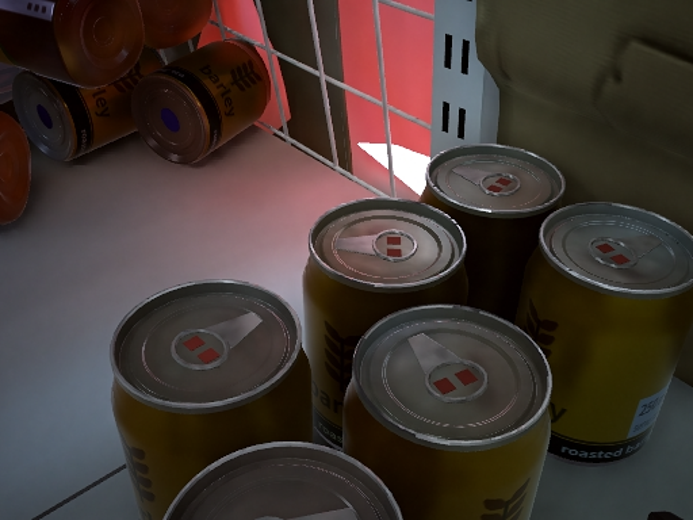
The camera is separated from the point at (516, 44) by 29.4 centimeters.
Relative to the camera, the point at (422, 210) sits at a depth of 30.2 centimeters.
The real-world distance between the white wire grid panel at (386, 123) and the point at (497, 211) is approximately 16.2 centimeters.
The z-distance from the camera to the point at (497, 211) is 29.8 centimeters.
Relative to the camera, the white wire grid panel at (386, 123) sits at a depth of 44.2 centimeters.
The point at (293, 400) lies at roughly 23.2 centimeters from the camera.
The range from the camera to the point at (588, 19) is 26.2 centimeters.
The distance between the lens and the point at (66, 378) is 34.8 centimeters.
